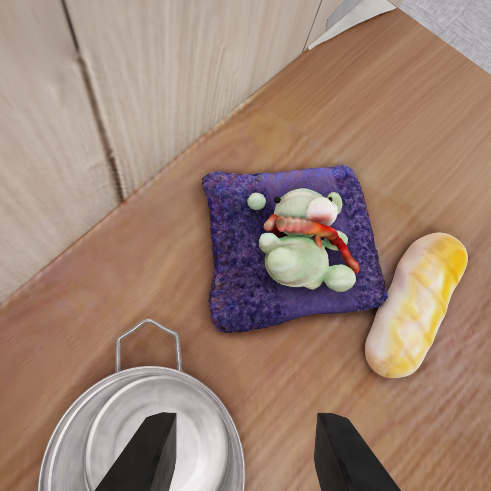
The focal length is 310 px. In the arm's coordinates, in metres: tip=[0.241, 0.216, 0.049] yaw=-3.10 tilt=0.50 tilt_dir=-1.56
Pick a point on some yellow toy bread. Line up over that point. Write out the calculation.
Yellow toy bread: at (405, 328)
Spot straight below the gripper: (244, 386)
Offset right in the image: about 0.091 m
Offset up in the image: about 0.034 m
Image right, in the arm's axes = (cos(yaw), sin(yaw)) = (cos(-3.10), sin(-3.10)) = (-0.999, -0.042)
Image up, in the arm's axes = (-sin(yaw), cos(yaw)) = (0.042, -0.999)
Move = offset right * image right + offset up * image up = 0.091 * (-0.999, -0.042) + 0.034 * (0.042, -0.999) = (-0.089, -0.038) m
New position = tip + move = (0.241, 0.216) + (-0.089, -0.038) = (0.152, 0.178) m
Length of the move = sqrt((-0.089)^2 + (-0.038)^2) = 0.097 m
Lined up before the move (within 0.02 m)? 0.097 >= 0.02, so no
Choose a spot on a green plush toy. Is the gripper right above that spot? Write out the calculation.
Green plush toy: at (300, 222)
Spot straight below the gripper: (244, 386)
Offset right in the image: about 0.029 m
Offset up in the image: about 0.090 m
Image right, in the arm's axes = (cos(yaw), sin(yaw)) = (cos(-3.10), sin(-3.10)) = (-0.999, -0.042)
Image up, in the arm's axes = (-sin(yaw), cos(yaw)) = (0.042, -0.999)
Move = offset right * image right + offset up * image up = 0.029 * (-0.999, -0.042) + 0.090 * (0.042, -0.999) = (-0.025, -0.091) m
New position = tip + move = (0.241, 0.216) + (-0.025, -0.091) = (0.216, 0.125) m
Length of the move = sqrt((-0.025)^2 + (-0.091)^2) = 0.094 m
Lined up (within 0.02 m)? 0.094 >= 0.02, so no
